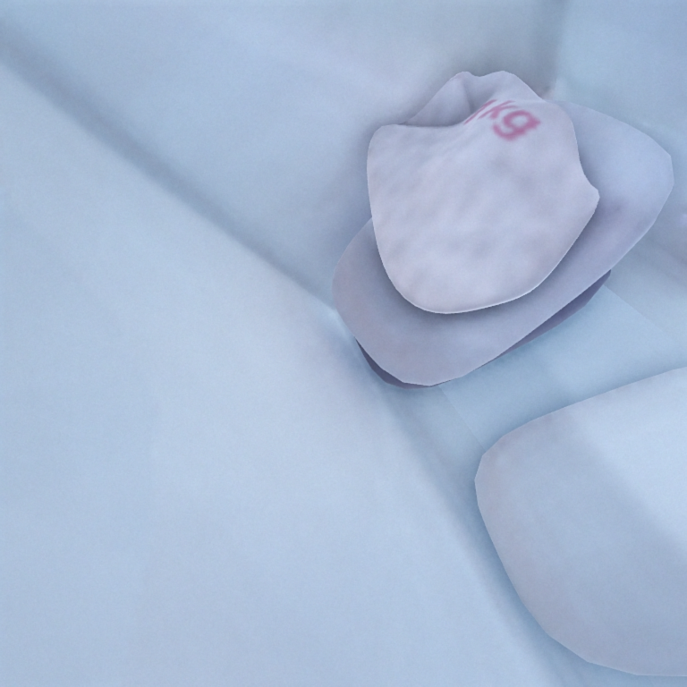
Operator: Give me the depth of point x=570, y=335.
Robot: 23.3 centimeters
Operator: Give me the depth of point x=141, y=29.
Robot: 12.6 centimeters
Operator: Give me the depth of point x=29, y=110.
Robot: 10.7 centimeters
Operator: Give me the depth of point x=414, y=253.
Robot: 14.9 centimeters
Operator: Give me the depth of point x=506, y=97.
Robot: 15.7 centimeters
Operator: Give me the depth of point x=75, y=341.
Robot: 6.5 centimeters
Operator: Tell me the distance from the viewpoint to point x=681, y=571.
Robot: 13.9 centimeters
